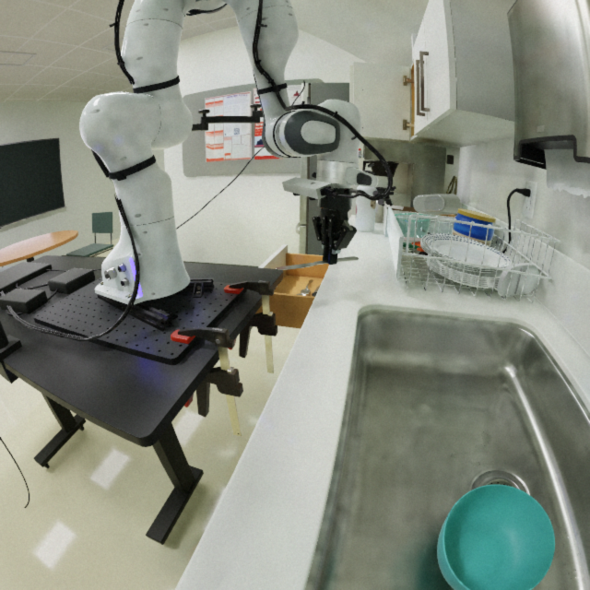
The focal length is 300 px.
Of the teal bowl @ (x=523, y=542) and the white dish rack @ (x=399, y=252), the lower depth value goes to the teal bowl.
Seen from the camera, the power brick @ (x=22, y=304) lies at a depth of 54.9 cm.
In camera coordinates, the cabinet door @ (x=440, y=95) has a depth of 67.6 cm.
